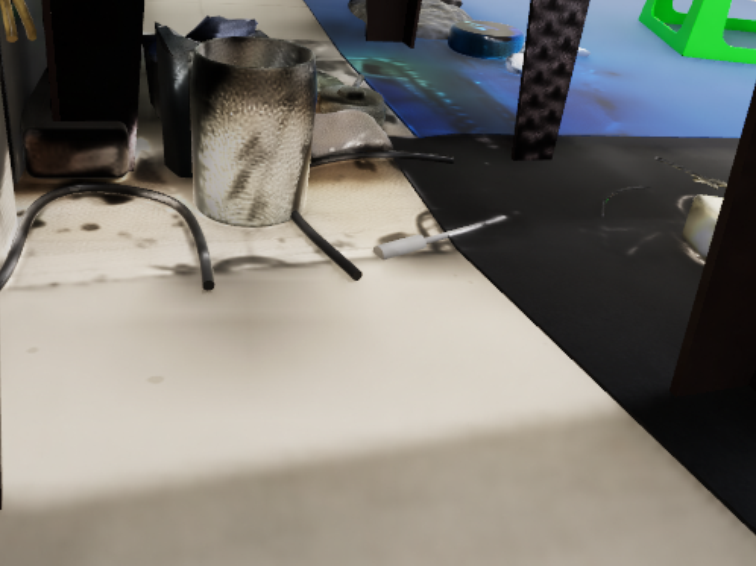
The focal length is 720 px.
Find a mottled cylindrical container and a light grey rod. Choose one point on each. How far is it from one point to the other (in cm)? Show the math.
Mottled cylindrical container: at (264, 111), depth ≈ 52.3 cm
Light grey rod: at (406, 246), depth ≈ 55.2 cm
Difference across the image ≈ 14.6 cm
Depth difference = 55.2 − 52.3 = 2.9 cm
Total distance = √(difference across the image² + depth difference²) = √(14.6² + 2.9²) = 14.9 cm
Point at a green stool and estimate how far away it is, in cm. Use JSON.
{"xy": [699, 37], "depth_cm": 118.7}
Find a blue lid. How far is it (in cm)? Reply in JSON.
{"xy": [503, 44], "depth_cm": 107.1}
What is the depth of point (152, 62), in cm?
73.7
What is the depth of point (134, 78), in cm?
60.9
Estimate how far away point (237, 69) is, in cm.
51.3
